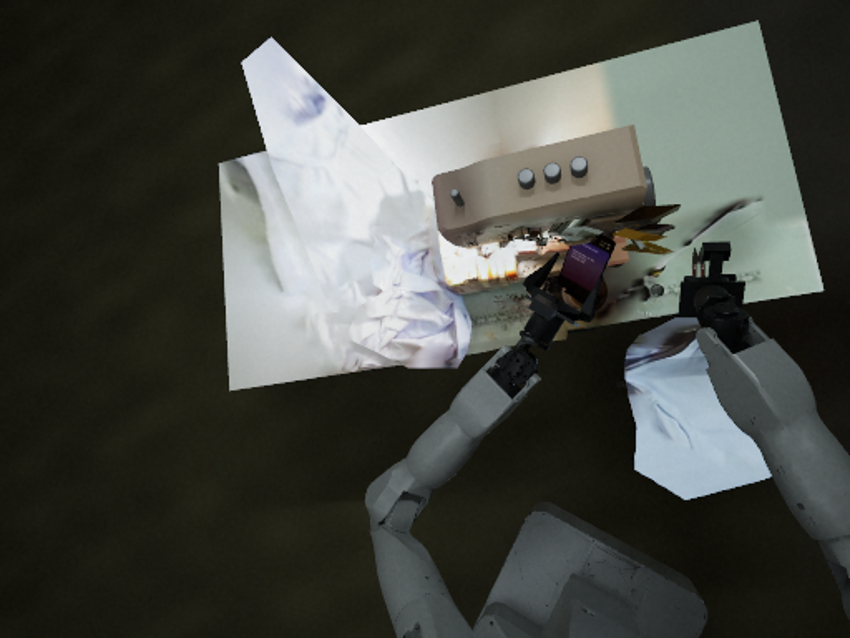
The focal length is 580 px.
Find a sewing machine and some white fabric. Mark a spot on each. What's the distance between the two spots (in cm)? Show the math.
Sewing machine: at (540, 185), depth ≈ 90.9 cm
White fabric: at (395, 326), depth ≈ 125.4 cm
Difference in the image plane ≈ 33.1 cm
Depth difference = 125.4 − 90.9 = 34.5 cm
Distance = √(difference in the image plane² + depth difference²) = √(33.1² + 34.5²) = 47.8 cm
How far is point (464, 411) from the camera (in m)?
1.115
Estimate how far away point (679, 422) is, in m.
1.224
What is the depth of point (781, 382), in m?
0.845
